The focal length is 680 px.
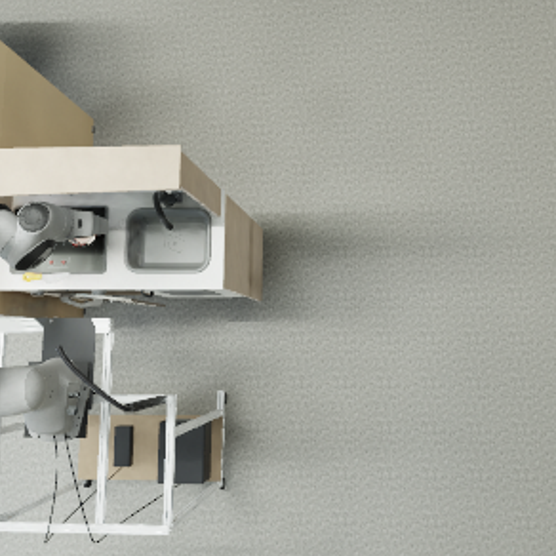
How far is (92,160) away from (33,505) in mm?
1205

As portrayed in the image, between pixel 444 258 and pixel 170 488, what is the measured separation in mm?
1256

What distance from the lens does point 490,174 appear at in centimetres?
249.2

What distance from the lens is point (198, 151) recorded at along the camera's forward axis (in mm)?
2670

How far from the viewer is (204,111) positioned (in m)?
2.682

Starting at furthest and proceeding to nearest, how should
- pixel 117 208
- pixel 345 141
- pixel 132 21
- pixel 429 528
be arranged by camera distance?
pixel 132 21, pixel 345 141, pixel 429 528, pixel 117 208

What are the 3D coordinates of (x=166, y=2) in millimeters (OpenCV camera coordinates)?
(-443, -1104, 2750)

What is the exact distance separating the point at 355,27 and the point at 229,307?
119.0cm

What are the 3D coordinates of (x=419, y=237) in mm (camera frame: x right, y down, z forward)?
(530, -153, 2510)

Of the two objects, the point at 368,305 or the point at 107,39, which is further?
the point at 107,39

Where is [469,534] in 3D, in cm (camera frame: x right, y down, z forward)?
(67.3, 89.7, 238.8)

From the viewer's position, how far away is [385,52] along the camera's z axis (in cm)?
259.6

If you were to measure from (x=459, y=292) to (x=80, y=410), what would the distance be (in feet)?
4.441

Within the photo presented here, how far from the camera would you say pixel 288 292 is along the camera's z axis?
100.99 inches

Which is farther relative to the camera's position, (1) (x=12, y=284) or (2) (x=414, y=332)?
(2) (x=414, y=332)

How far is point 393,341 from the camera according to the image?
98.02 inches

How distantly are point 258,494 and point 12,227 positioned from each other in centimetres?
134.6

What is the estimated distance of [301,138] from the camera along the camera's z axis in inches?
102.90

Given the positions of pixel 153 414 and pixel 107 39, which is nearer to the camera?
pixel 153 414

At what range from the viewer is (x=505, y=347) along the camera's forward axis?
242.7cm

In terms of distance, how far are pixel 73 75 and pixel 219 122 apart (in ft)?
2.077

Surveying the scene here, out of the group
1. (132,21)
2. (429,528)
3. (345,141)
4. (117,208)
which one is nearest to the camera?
(117,208)

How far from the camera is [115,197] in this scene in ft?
6.488
